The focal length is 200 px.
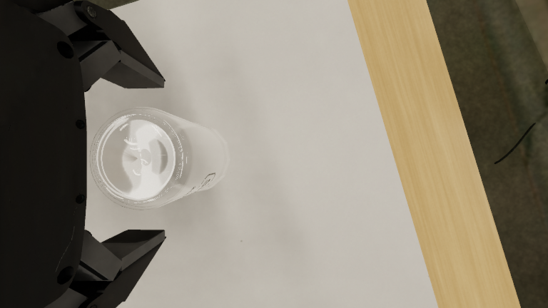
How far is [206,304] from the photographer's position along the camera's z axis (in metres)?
0.23

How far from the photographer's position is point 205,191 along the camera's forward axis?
228mm

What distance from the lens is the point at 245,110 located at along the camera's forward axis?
0.745 ft

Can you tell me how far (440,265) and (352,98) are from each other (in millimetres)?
230

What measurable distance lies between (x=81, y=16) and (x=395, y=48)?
0.29 metres

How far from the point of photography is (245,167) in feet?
0.74

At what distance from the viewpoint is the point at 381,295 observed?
0.725 ft

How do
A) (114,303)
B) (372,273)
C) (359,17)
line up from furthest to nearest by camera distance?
(359,17)
(372,273)
(114,303)

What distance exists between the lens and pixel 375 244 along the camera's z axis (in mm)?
222

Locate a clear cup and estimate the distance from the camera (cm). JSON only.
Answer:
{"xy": [143, 145], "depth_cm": 13.1}

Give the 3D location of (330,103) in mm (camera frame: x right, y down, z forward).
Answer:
(65, -58, 224)

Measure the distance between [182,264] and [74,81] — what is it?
0.752ft

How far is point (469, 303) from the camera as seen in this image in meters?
0.24

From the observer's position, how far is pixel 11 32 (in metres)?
0.05

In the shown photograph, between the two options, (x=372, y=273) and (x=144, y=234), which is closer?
(x=144, y=234)

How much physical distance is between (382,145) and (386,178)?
3.7 cm

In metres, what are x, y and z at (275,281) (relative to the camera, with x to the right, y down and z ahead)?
(0.001, 0.146, 0.225)

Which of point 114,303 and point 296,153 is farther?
point 296,153
